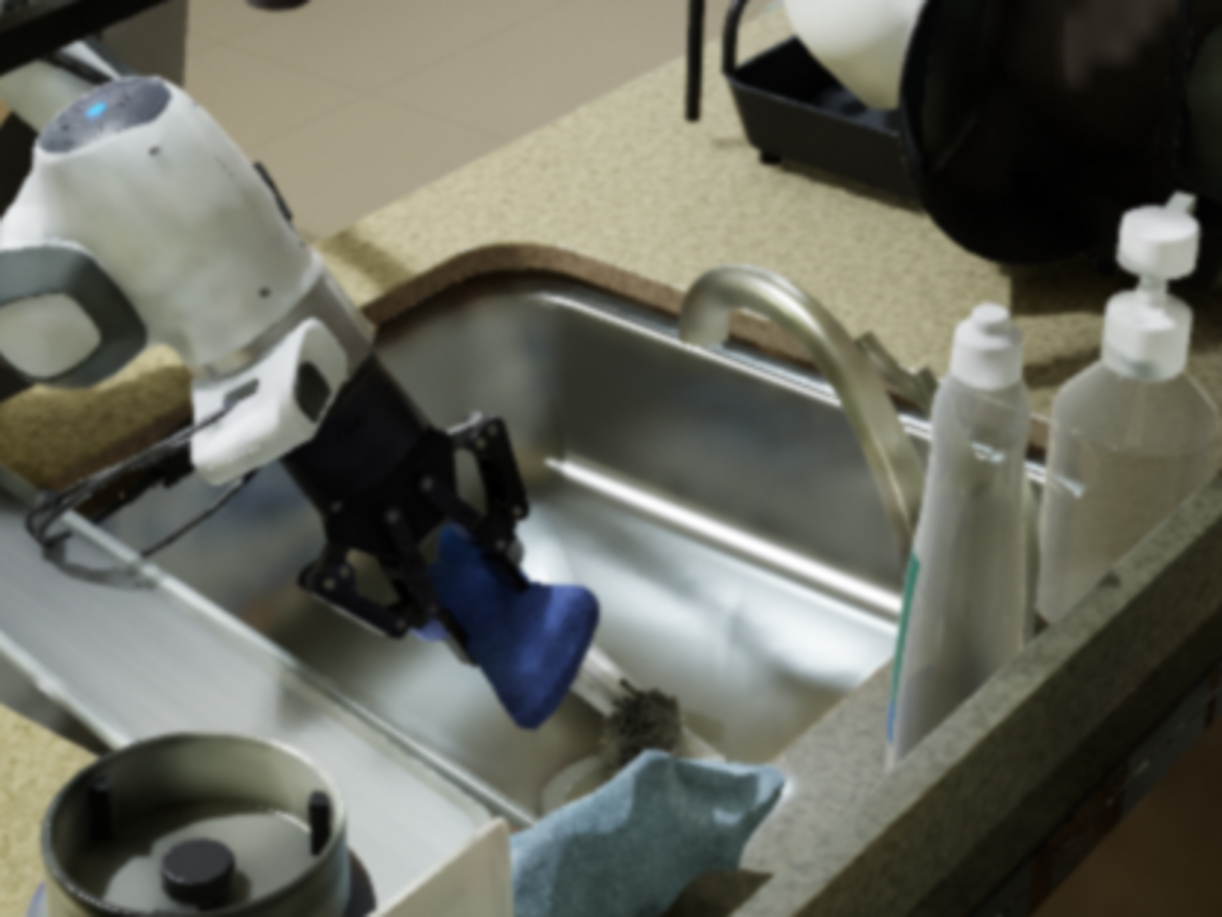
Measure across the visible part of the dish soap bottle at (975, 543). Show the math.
True size ~ 4.8 cm
Endpoints: (913, 535), (1024, 550)
Size in the image = sqrt((1024 - 913)**2 + (550 - 535)**2) = 112 px
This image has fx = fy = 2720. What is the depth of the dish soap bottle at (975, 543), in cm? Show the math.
Depth = focal length * true size / size in the image = 2720 * 4.8 / 112 = 116.6 cm
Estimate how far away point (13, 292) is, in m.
1.34
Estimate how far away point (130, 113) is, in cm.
130.4
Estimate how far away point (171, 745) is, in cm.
103.6
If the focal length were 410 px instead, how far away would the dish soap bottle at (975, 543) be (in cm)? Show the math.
Depth = focal length * true size / size in the image = 410 * 4.8 / 112 = 17.6 cm
